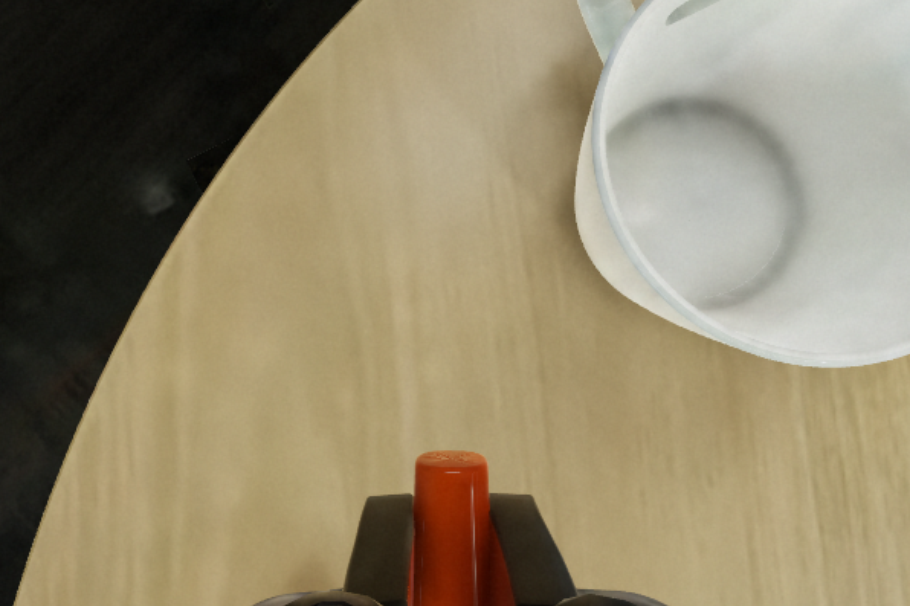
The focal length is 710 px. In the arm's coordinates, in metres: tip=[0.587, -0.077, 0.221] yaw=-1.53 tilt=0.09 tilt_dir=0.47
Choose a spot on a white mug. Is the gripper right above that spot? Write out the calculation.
White mug: pixel (831, 148)
Spot straight below the gripper: (452, 432)
Gap right in the picture ≈ 0.115 m
Gap up in the picture ≈ 0.087 m
Picture right, in the arm's axes = (cos(yaw), sin(yaw)) = (cos(-1.53), sin(-1.53)) = (0.041, -0.999)
Picture up, in the arm's axes = (-sin(yaw), cos(yaw)) = (0.999, 0.041)
Move = gap right × picture right + gap up × picture up = 0.115 × (0.041, -0.999) + 0.087 × (0.999, 0.041) = (0.092, -0.111) m
Target = tip + move = (0.587, -0.077) + (0.092, -0.111) = (0.679, -0.188) m
Length of the move = √(0.092² + (-0.111)²) = 0.144 m
Lined up (within 0.02 m)? 0.144 ≥ 0.02, so no
